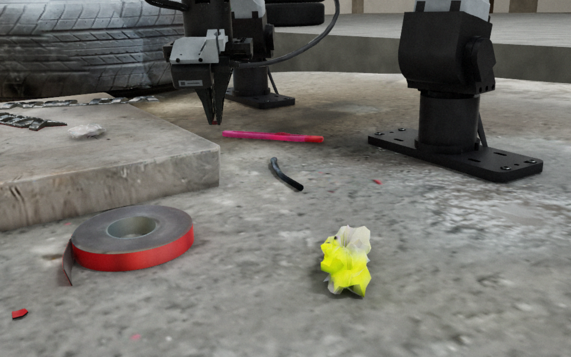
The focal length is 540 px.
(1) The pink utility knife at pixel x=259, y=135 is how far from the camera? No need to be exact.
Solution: 70 cm
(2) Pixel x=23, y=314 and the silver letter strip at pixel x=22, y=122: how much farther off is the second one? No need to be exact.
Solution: 32 cm
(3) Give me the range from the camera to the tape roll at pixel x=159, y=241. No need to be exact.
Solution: 38 cm
